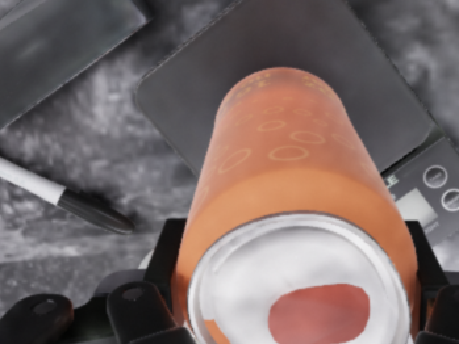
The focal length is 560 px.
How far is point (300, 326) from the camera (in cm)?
13.4
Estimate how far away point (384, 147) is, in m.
0.320
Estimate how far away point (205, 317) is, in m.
0.136
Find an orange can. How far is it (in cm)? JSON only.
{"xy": [284, 230], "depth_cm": 12.9}
